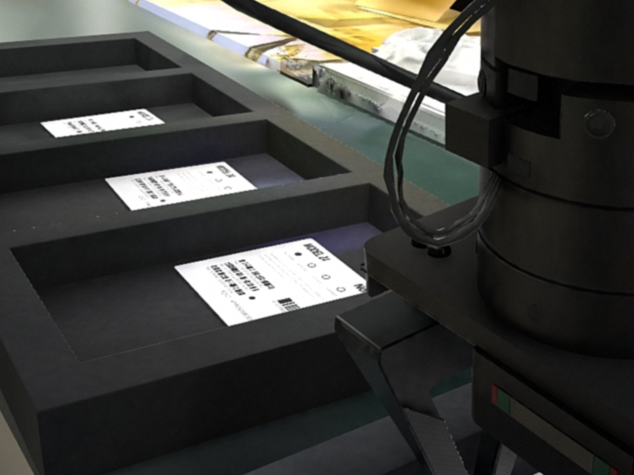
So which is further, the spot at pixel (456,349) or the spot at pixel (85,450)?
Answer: the spot at pixel (85,450)
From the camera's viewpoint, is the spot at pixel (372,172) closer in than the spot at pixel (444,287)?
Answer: no
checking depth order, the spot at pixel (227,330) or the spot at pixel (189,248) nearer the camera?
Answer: the spot at pixel (227,330)
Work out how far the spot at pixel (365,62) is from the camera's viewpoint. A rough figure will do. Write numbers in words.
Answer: twelve inches
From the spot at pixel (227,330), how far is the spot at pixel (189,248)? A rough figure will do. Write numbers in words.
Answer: four inches
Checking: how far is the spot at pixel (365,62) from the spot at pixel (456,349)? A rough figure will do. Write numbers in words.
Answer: four inches
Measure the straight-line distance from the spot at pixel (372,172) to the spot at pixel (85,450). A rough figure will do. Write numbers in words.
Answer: nine inches
